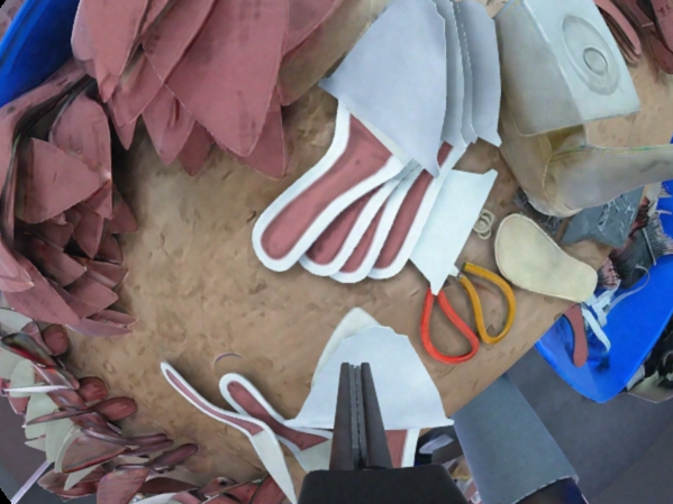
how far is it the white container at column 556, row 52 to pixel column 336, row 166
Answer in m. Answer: 0.199
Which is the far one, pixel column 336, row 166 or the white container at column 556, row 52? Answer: pixel column 336, row 166
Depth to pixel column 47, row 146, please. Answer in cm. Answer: 16.0
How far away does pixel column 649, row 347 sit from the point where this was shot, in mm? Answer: 396
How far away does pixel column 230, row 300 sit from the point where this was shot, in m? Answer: 0.298
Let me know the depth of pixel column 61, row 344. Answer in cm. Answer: 32.1
